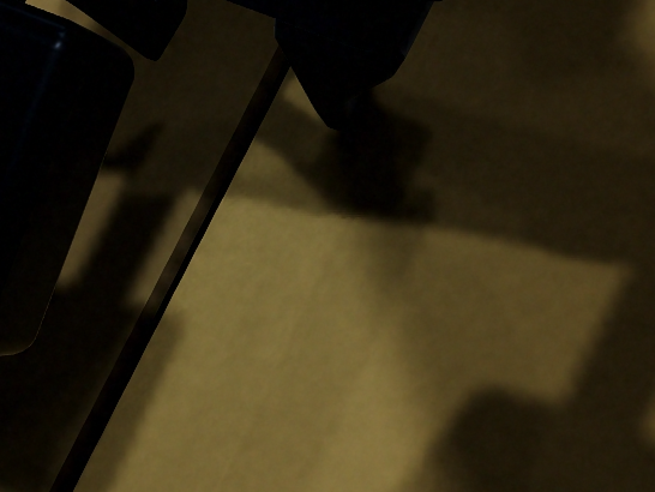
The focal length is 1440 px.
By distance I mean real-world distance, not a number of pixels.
The distance separating pixel <91, 89> and pixel <361, 451> is roughly 107 millimetres.
The range from the camera to pixel <91, 89> is 170 millimetres.
The camera depth at pixel <200, 367> is 283 millimetres.
The real-world distance between pixel <473, 382> and pixel <246, 207> is approximately 71 millimetres.
Pixel <522, 341> lies at a distance from pixel <200, 367> of about 67 millimetres.
In this photo, of pixel <246, 207> and pixel <522, 341>, the more distant one is pixel <246, 207>.
